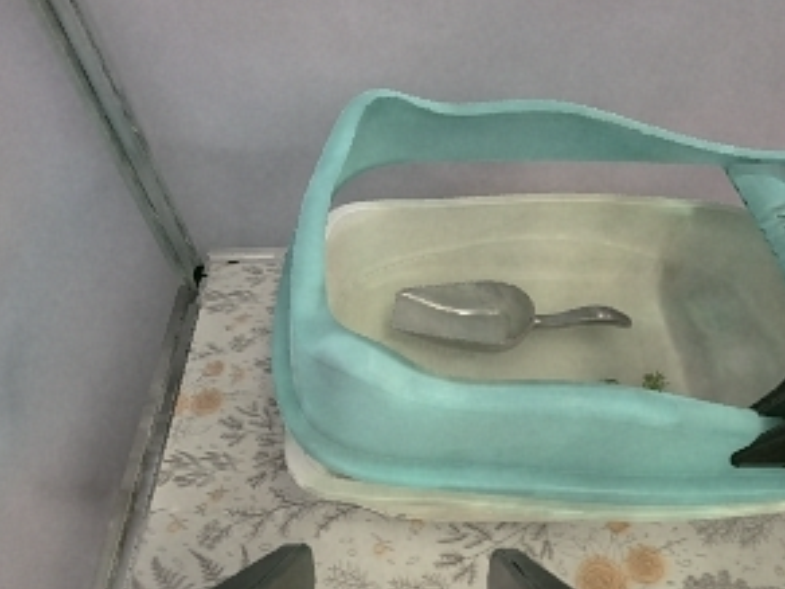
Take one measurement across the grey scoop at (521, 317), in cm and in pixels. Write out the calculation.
Real span: about 23.2 cm
Endpoints: (393, 317), (631, 317)
Span in pixels = 631 - 393 = 238 px
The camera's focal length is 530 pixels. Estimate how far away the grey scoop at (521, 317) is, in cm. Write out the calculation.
Depth = focal length * real span / span in pixels = 530 * 23.2 / 238 = 51.7 cm
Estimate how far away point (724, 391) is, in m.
0.522
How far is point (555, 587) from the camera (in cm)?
7.3
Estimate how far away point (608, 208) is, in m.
0.546
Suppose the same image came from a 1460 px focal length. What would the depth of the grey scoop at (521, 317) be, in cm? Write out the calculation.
Depth = focal length * real span / span in pixels = 1460 * 23.2 / 238 = 142.3 cm
